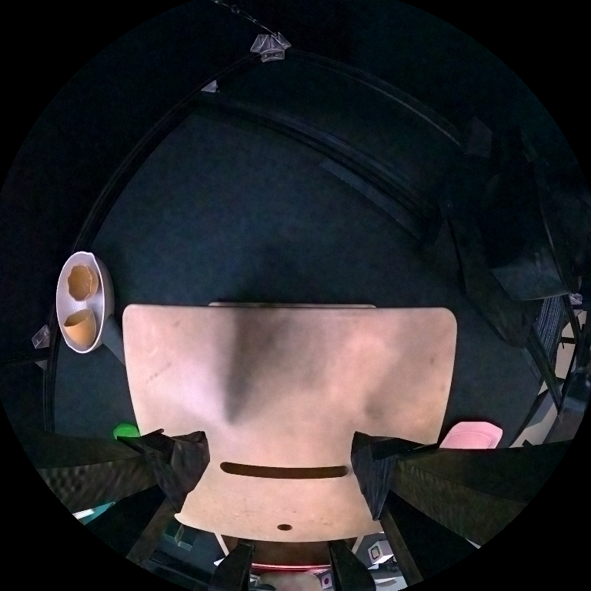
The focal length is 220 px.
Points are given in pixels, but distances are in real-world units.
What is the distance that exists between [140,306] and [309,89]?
31.9 centimetres

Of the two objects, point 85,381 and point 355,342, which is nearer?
point 355,342

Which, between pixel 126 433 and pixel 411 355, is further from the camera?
pixel 126 433

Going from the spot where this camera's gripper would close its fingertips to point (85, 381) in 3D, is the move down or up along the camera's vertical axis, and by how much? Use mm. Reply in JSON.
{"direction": "down", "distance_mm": 68}

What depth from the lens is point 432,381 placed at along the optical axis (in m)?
0.073

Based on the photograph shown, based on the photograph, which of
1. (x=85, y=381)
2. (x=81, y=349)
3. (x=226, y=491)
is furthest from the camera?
(x=85, y=381)

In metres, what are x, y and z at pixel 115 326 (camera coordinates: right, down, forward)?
(-0.178, 0.031, 0.160)

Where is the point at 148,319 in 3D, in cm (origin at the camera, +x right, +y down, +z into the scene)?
(-6.1, 1.0, 7.4)

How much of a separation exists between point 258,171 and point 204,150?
0.078m

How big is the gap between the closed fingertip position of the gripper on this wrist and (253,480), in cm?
3.7

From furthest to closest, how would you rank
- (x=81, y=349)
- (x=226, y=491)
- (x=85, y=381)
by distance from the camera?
(x=85, y=381)
(x=81, y=349)
(x=226, y=491)

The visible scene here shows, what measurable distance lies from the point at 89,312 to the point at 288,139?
0.305 meters

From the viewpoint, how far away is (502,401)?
179 mm

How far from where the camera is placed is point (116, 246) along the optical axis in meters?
0.186

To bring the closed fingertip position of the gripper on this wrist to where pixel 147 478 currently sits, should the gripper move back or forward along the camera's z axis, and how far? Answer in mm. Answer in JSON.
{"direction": "back", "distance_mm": 33}

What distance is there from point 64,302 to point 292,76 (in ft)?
1.458

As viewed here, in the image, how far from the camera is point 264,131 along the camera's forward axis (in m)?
0.193

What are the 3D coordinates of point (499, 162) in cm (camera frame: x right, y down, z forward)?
(25.7, -16.7, 14.4)

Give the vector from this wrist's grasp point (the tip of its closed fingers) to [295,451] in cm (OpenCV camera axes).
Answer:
(0.6, 1.3, 1.2)

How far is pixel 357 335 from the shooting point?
0.074 meters

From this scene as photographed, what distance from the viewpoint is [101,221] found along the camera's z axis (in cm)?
18.4

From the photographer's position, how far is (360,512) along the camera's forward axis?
7.0 cm

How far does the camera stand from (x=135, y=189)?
0.620 feet

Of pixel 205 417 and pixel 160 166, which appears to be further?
pixel 160 166

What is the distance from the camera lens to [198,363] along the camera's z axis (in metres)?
0.074

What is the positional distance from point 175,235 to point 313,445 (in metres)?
0.209

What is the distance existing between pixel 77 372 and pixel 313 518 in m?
0.340
